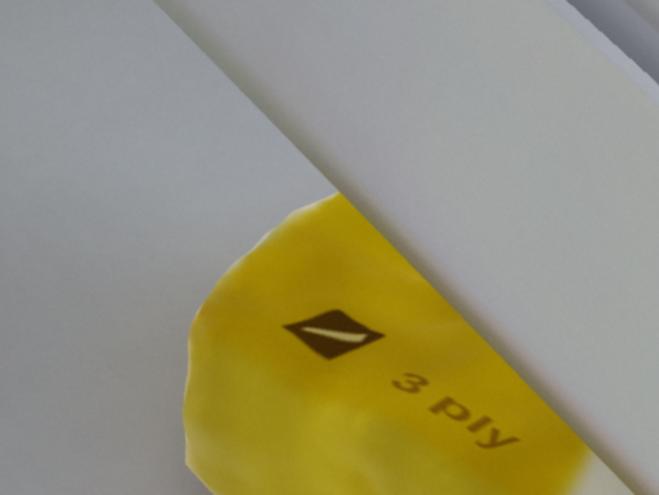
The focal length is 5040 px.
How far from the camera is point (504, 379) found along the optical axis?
3.200ft

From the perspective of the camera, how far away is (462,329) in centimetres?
99.0

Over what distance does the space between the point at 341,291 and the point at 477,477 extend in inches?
2.50

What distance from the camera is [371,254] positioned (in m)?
1.012

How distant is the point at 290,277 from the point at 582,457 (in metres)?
0.082

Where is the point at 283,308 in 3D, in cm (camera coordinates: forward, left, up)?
(99.9, 0.9, -1.2)

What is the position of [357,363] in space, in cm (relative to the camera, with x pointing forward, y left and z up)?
(98.3, -0.5, -2.3)

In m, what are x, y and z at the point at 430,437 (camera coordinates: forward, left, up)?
(0.961, -0.019, -0.036)

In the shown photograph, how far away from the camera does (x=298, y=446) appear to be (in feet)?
3.230

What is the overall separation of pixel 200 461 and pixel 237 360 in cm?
3.2

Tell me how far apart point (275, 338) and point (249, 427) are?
18 mm

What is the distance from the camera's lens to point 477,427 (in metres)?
0.963

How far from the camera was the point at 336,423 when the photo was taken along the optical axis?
974 millimetres

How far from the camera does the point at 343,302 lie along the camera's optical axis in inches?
39.24

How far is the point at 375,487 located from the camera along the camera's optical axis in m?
0.977

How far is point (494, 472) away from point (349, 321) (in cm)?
5.5

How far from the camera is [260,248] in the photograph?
40.01 inches
